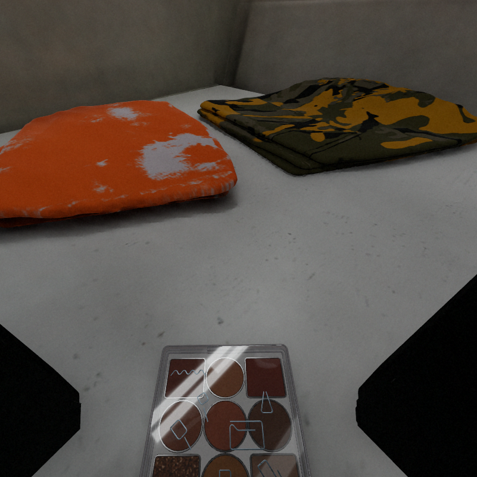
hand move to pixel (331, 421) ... Right 50 millimeters, then down 28 millimeters, then forward 31 millimeters
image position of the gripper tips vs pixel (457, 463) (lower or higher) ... Higher
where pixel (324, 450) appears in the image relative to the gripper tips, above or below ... Below
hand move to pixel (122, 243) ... Left 78 millimeters, then up 63 millimeters, then forward 109 millimeters
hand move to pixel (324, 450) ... Right 44 millimeters, then down 35 millimeters, then forward 25 millimeters
